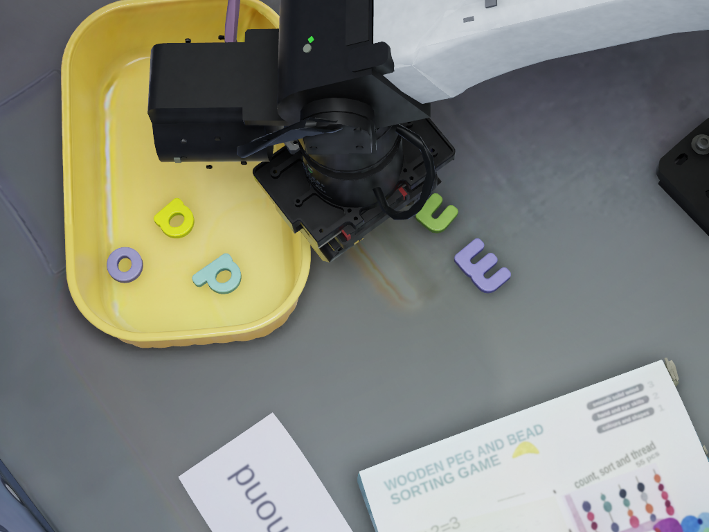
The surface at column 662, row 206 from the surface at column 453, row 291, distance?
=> 15.8 cm.
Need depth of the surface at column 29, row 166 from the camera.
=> 103.8 cm.
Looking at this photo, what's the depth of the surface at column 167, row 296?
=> 100.7 cm.
